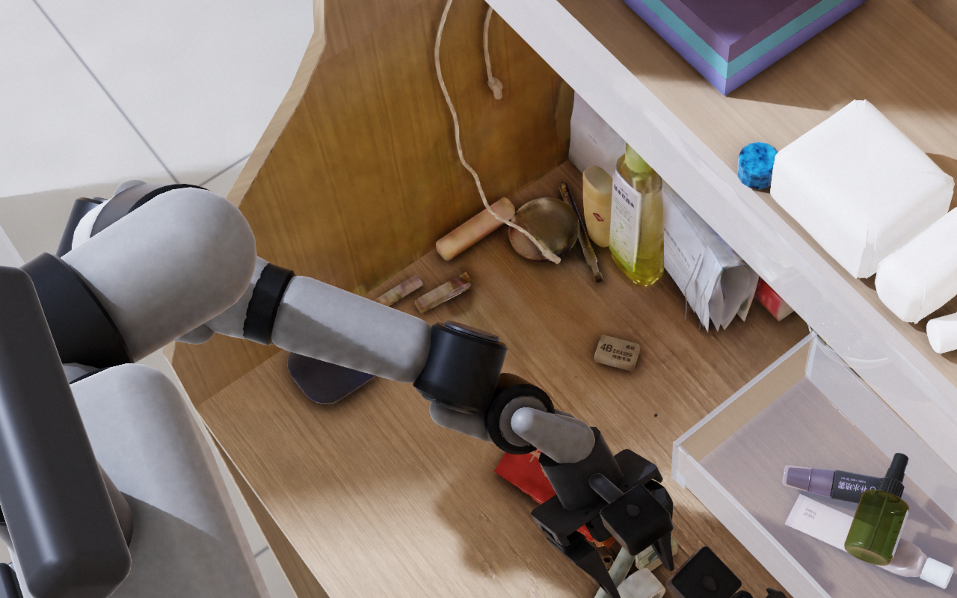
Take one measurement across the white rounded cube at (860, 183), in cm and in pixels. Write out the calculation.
Physical size ≈ 9.4 cm
Opposite edges: (810, 235), (907, 137)
Apparent size = √((907 − 810)² + (235 − 137)²) = 138 px
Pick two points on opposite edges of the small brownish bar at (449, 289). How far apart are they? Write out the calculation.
Physical size ≈ 6.0 cm
Opposite edges: (416, 307), (470, 279)
Apparent size = √((470 − 416)² + (307 − 279)²) = 61 px
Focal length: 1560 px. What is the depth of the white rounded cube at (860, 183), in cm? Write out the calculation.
Depth = focal length × physical size ÷ apparent size = 1560 × 9.4 ÷ 138 = 106.3 cm
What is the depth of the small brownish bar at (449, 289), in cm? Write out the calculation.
Depth = focal length × physical size ÷ apparent size = 1560 × 6.0 ÷ 61 = 153.4 cm
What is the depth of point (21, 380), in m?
0.714
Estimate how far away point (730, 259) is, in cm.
139.4
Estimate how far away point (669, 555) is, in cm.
131.7
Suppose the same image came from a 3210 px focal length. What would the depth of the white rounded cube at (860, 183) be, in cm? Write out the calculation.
Depth = focal length × physical size ÷ apparent size = 3210 × 9.4 ÷ 138 = 218.7 cm
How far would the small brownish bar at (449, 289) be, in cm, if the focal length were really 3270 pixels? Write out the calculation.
Depth = focal length × physical size ÷ apparent size = 3270 × 6.0 ÷ 61 = 321.6 cm
